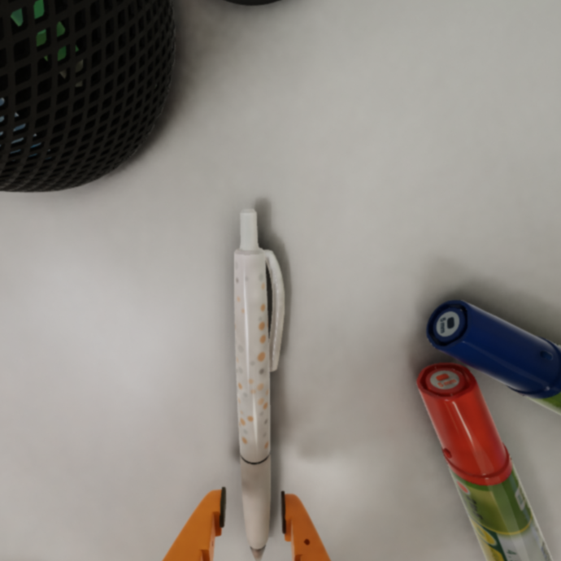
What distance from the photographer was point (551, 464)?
12.0 centimetres

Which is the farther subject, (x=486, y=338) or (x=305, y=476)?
(x=305, y=476)

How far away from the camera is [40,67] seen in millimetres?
68

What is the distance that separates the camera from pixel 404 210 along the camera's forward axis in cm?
8.8

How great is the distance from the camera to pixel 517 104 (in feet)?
0.268

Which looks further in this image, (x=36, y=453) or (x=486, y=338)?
(x=36, y=453)

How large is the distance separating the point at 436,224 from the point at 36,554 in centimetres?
20.9

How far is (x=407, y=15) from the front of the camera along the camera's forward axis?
7.3 cm

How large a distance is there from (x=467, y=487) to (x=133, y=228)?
0.463ft

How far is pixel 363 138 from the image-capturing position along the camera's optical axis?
0.081 meters

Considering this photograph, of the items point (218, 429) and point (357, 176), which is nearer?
point (357, 176)

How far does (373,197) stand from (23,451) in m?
0.160

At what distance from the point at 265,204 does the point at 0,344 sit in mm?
105

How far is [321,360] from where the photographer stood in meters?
0.101

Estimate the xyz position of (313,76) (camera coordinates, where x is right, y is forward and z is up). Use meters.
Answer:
(0.009, 0.076, 0.059)

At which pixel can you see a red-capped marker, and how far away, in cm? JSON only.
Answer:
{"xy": [508, 512], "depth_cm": 9.6}

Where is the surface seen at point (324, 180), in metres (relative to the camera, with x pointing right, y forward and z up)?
(0.014, 0.084, 0.032)

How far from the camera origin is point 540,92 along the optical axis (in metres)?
0.081
